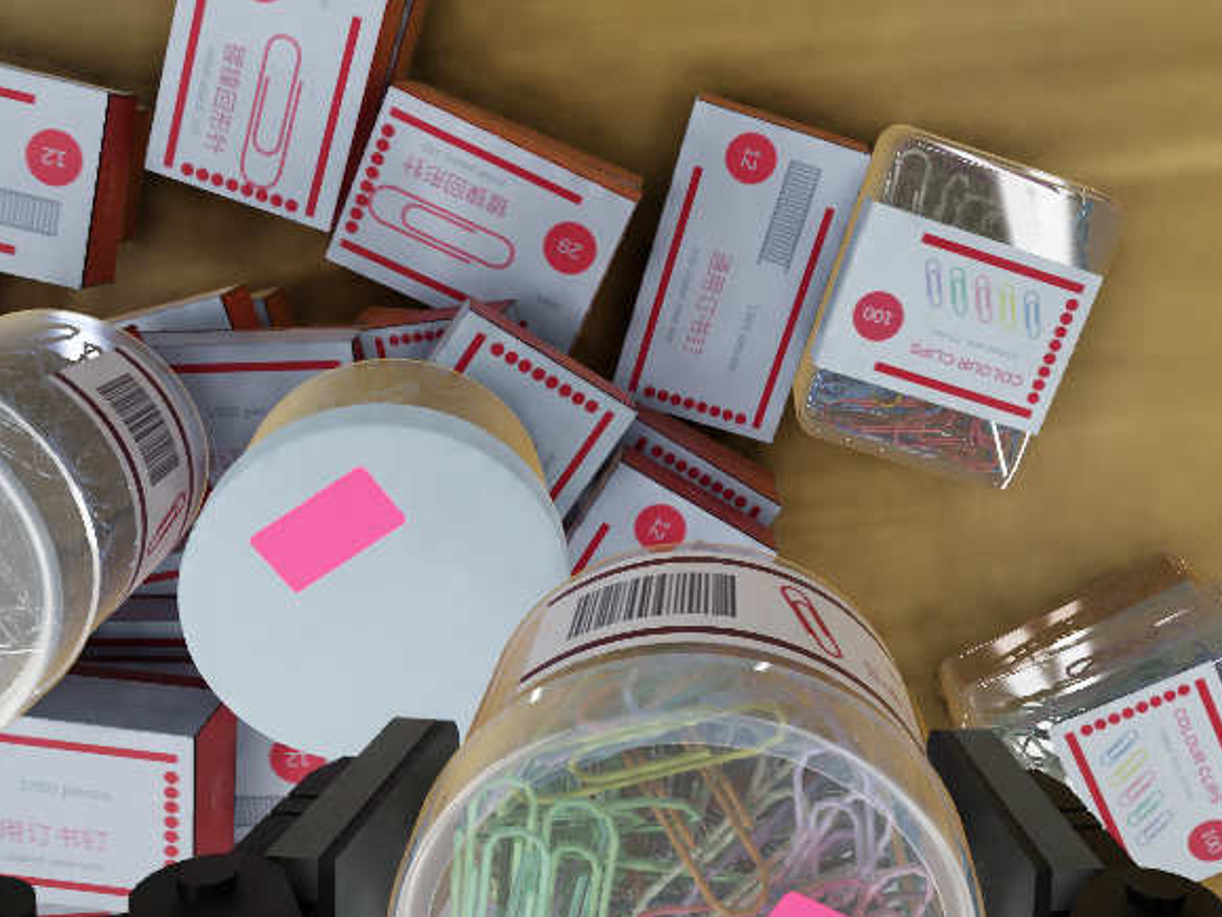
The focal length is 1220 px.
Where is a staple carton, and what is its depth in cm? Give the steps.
Location: (744, 300)
Edges: (690, 419), (787, 118)
Size in pixels = √((787 − 690)² + (419 − 118)²) = 316 px
True size ≈ 6.9 cm
Depth = focal length × true size / size in pixels = 1220 × 6.9 / 316 = 26.6 cm
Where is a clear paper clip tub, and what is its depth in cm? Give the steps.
Location: (789, 631)
Edges: (509, 638), (888, 654)
Size in pixels = √((888 − 509)² + (654 − 638)²) = 379 px
True size ≈ 4.5 cm
Depth = focal length × true size / size in pixels = 1220 × 4.5 / 379 = 14.5 cm
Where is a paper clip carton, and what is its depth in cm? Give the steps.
Location: (443, 190)
Edges: (360, 165), (604, 276)
Size in pixels = √((604 − 360)² + (276 − 165)²) = 268 px
True size ≈ 5.2 cm
Depth = focal length × true size / size in pixels = 1220 × 5.2 / 268 = 23.7 cm
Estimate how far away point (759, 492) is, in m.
0.265
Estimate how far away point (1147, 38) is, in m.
0.262
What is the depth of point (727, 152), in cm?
25.3
